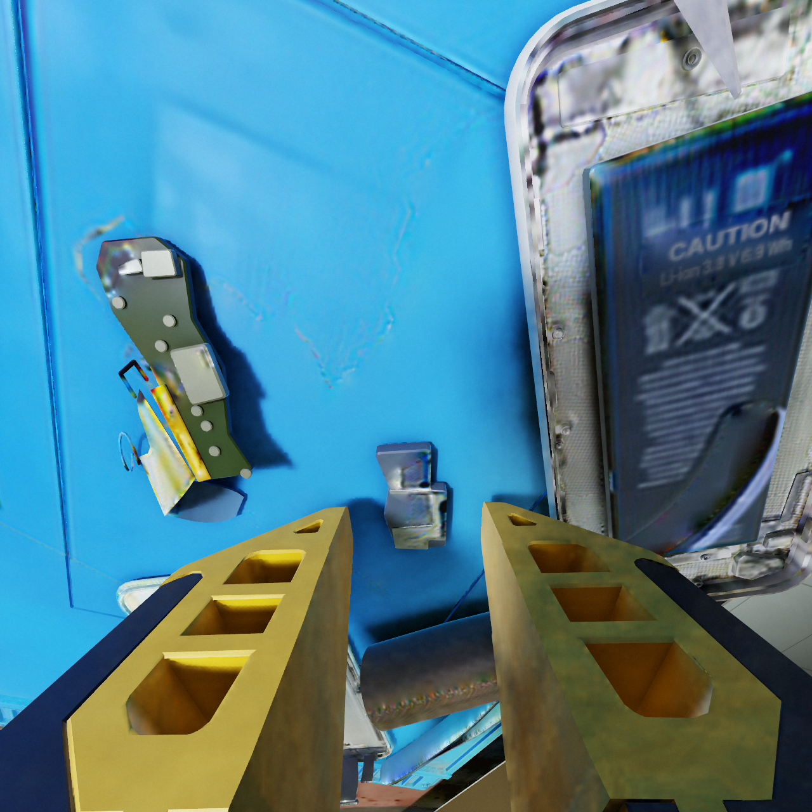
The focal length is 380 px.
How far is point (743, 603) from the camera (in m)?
1.34
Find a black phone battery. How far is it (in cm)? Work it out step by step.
Location: (706, 348)
Edge pixels: (593, 333), (807, 317)
Size in pixels = sqrt((807 - 593)^2 + (333 - 317)^2) = 215 px
Real size ≈ 3.8 cm
Distance from the camera = focal length * real size / size in pixels = 380 * 3.8 / 215 = 6.7 cm
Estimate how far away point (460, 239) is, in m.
0.07
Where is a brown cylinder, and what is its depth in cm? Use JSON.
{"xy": [423, 680], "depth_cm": 11.2}
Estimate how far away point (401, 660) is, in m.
0.12
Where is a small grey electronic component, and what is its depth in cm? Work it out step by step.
Location: (425, 507)
Edge pixels: (386, 499), (446, 491)
Size in pixels = sqrt((446 - 386)^2 + (499 - 491)^2) = 61 px
Real size ≈ 1.5 cm
Distance from the camera = focal length * real size / size in pixels = 380 * 1.5 / 61 = 9.3 cm
